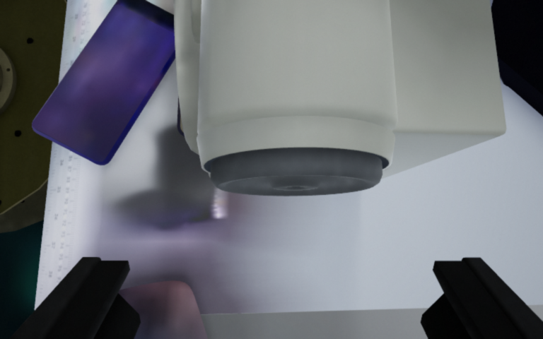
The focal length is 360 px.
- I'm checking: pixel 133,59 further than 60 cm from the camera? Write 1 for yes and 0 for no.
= 0
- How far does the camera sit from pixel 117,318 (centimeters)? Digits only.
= 9.2
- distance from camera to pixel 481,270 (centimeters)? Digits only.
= 8.7
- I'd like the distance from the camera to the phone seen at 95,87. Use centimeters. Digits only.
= 33.5
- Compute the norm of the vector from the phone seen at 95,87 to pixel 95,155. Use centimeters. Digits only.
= 6.6
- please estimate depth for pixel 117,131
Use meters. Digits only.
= 0.329
